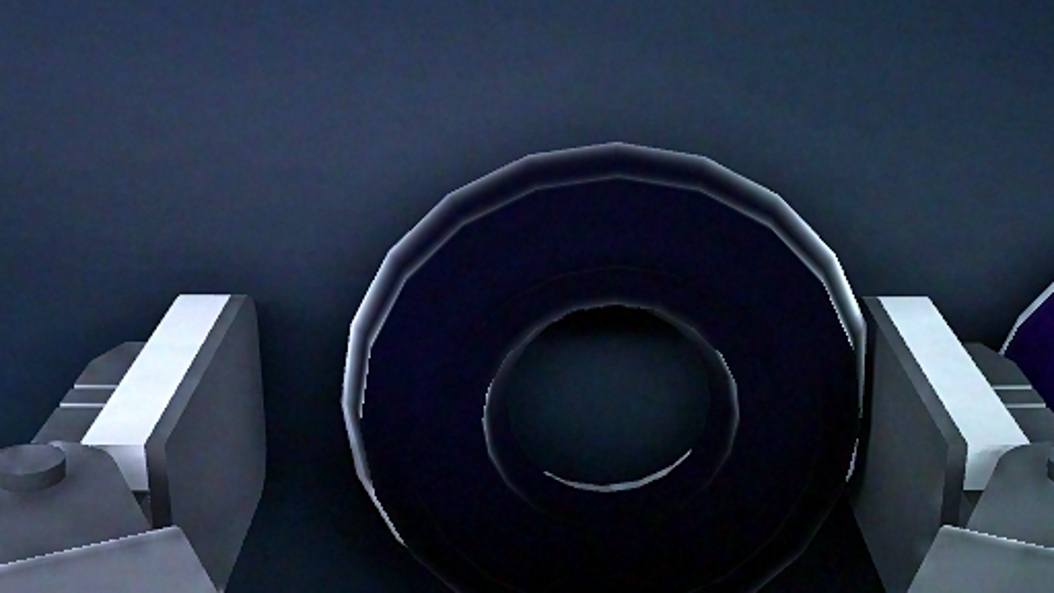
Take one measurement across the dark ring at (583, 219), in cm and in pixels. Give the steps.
Real size ≈ 5.0 cm
Edge pixels: (348, 355), (860, 424)
Apparent size = √((860 - 348)² + (424 - 355)²) = 517 px
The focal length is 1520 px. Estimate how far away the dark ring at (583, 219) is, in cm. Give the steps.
Distance from the camera = focal length × real size / apparent size = 1520 × 5.0 / 517 = 14.7 cm
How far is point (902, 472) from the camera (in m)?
0.13
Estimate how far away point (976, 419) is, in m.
0.12
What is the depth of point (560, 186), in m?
0.14
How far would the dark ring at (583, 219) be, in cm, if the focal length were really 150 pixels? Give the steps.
Distance from the camera = focal length × real size / apparent size = 150 × 5.0 / 517 = 1.5 cm
